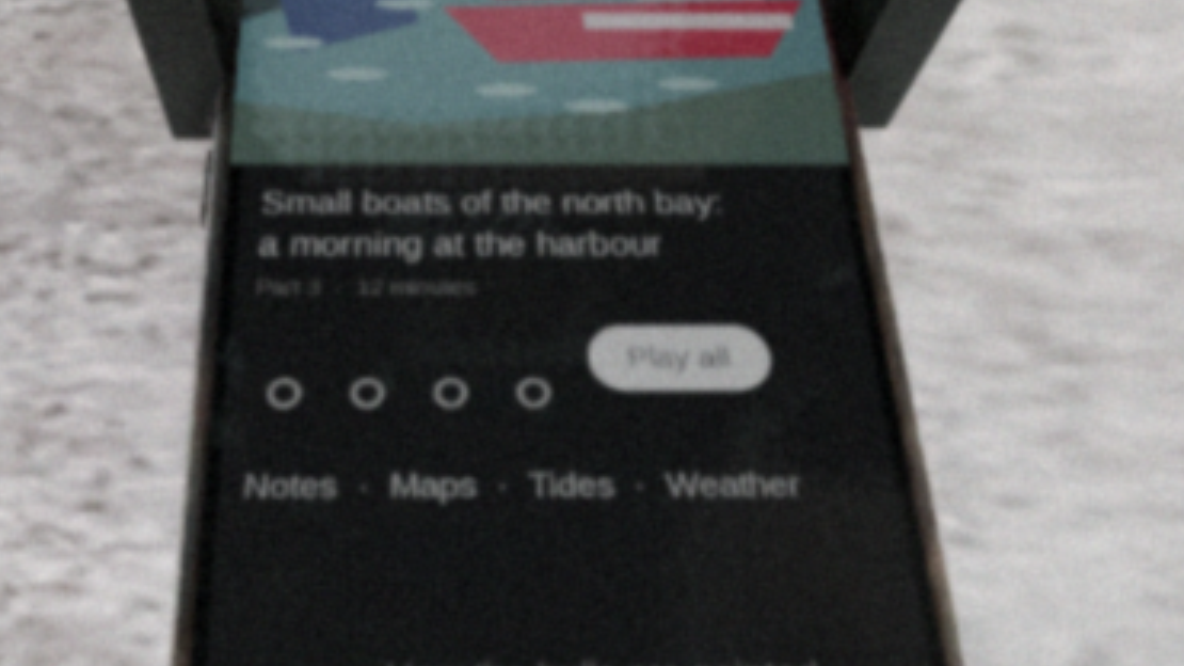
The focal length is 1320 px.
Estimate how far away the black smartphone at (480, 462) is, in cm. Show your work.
Real size ≈ 7.1 cm
Endpoints: (185, 462), (924, 462)
Size in pixels = 924 − 185 = 739 px
Distance from the camera = focal length × real size ÷ size in pixels = 1320 × 7.1 ÷ 739 = 12.7 cm
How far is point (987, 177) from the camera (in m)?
0.252
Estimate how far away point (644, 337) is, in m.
0.132
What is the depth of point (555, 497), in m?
0.124
